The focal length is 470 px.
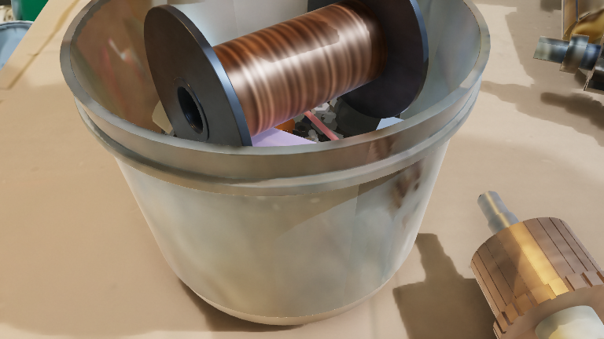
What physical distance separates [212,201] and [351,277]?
51 millimetres

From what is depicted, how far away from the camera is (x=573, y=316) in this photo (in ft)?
0.40

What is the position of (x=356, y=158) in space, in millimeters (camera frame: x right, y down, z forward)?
(11, -2, 94)

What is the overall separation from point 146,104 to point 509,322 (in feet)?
0.44

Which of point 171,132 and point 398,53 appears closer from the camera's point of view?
point 398,53

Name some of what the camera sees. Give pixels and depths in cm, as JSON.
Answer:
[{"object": "copper wire spool", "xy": [249, 82], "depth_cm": 12.2}, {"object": "thin pink rod", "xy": [329, 133], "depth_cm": 16.1}]

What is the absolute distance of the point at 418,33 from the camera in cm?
13.4

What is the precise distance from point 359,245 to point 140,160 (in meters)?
0.06

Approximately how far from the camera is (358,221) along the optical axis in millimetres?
115

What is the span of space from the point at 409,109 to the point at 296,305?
0.08 m

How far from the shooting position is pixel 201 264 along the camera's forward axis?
0.13 meters

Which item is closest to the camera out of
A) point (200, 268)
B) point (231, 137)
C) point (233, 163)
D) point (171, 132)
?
point (233, 163)

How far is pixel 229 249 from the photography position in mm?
119

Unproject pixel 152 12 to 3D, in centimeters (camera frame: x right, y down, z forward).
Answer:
(-3.8, -4.0, 12.0)

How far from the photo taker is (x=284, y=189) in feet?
0.31

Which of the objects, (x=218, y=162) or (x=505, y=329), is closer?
(x=218, y=162)

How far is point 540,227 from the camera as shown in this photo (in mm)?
132

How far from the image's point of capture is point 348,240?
11.9 centimetres
